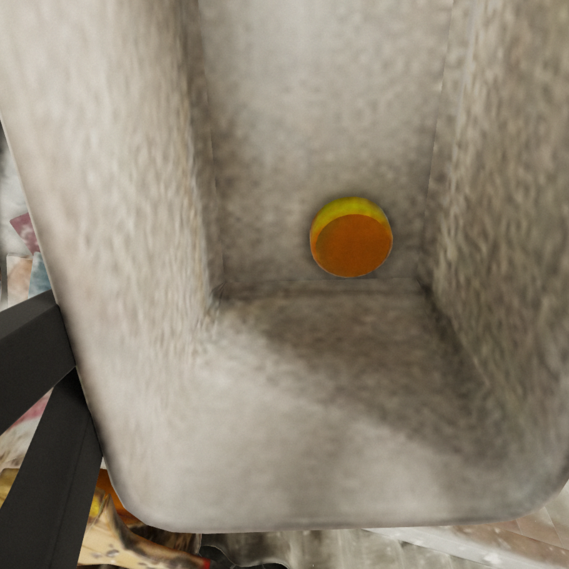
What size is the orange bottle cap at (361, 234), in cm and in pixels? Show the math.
Actual span ~ 1.8 cm
Edges: (310, 247), (390, 227)
Span in the image = sqrt((390 - 310)**2 + (247 - 227)**2) = 82 px
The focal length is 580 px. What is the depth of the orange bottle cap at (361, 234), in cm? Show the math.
Distance from the camera = focal length * actual span / span in the image = 580 * 1.8 / 82 = 12.7 cm
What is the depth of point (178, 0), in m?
0.100
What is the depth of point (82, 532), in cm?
8.1
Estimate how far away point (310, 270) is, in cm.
13.6
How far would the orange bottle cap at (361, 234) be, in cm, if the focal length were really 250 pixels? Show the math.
Distance from the camera = focal length * actual span / span in the image = 250 * 1.8 / 82 = 5.5 cm
